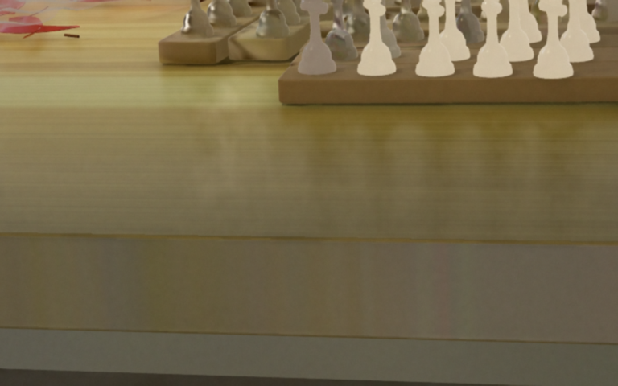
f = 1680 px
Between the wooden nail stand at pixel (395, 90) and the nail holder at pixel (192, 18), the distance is 10.9 centimetres.
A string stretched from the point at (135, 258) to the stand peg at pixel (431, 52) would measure 15.1 centimetres.
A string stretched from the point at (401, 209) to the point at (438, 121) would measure 9.1 centimetres.
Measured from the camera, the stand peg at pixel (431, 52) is 51.7 centimetres away.
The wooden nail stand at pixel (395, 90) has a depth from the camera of 51.9 centimetres.
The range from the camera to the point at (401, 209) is 41.2 centimetres.
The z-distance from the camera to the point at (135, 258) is 40.3 centimetres.
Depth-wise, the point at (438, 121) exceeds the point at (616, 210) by 9.5 centimetres.
